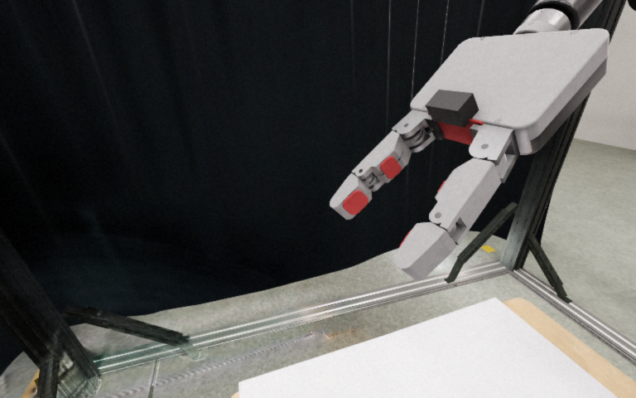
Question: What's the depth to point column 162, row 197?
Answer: 116 centimeters

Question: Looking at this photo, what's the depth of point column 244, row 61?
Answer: 106 centimeters

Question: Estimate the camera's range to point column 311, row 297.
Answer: 138 centimeters

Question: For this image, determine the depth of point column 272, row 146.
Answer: 120 centimeters

